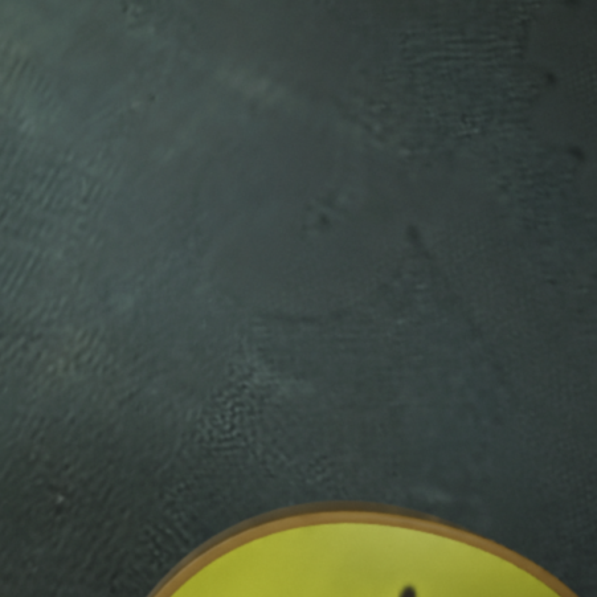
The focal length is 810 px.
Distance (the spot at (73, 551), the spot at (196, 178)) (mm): 72
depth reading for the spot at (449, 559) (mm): 64
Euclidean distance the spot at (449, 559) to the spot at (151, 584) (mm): 93
